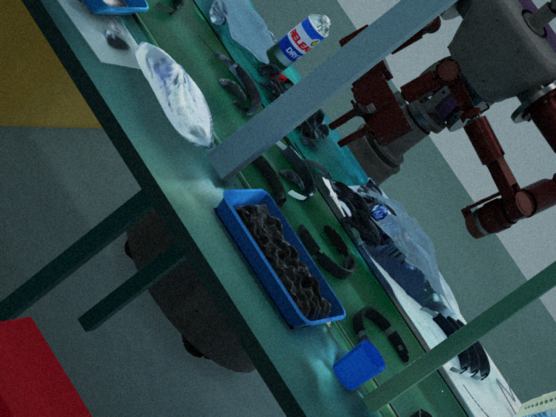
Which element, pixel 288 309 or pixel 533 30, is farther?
pixel 533 30

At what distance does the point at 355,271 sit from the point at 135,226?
3.224ft

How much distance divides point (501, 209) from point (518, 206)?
0.05 m

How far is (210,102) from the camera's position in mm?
4281

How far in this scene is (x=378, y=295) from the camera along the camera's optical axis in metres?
4.38

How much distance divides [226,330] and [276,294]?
123.5 cm

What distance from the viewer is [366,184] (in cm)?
474.5

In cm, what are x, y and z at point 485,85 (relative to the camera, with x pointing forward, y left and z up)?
(486.5, -52.6, 31.1)

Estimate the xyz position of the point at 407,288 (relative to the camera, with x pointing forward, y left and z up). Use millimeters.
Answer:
(4508, -304, -188)

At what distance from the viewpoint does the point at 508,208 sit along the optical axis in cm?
451.7

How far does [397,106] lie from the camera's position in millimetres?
4482

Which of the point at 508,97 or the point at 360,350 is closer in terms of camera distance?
the point at 360,350

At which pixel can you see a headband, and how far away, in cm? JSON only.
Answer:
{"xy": [311, 187], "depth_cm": 439.8}

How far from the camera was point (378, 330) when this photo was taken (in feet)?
13.94

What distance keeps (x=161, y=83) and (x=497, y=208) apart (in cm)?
102.6

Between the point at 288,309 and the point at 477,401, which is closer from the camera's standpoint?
the point at 288,309

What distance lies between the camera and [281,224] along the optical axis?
13.290ft

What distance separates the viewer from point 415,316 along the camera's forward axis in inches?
176.03

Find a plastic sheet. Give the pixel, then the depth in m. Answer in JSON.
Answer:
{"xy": [238, 17], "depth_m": 4.701}
